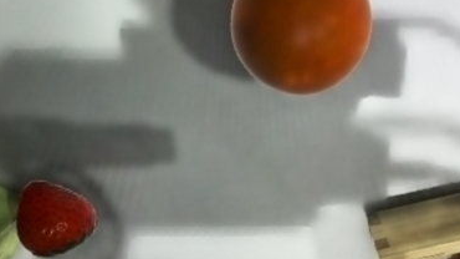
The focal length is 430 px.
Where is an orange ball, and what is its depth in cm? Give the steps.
Position in the image: (310, 39)
Edges: (231, 20), (371, 20)
Apparent size = 371 - 231 = 140 px
Real size ~ 6.6 cm
Depth = focal length * real size / apparent size = 430 * 6.6 / 140 = 20.3 cm
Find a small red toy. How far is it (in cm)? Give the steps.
Position in the image: (56, 211)
Edges: (43, 257), (65, 189)
Apparent size = sqrt((65 - 43)**2 + (257 - 189)**2) = 71 px
Real size ~ 4.4 cm
Depth = focal length * real size / apparent size = 430 * 4.4 / 71 = 26.6 cm
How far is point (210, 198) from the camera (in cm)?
29.7
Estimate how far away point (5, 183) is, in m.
0.293
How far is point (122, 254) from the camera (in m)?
0.315
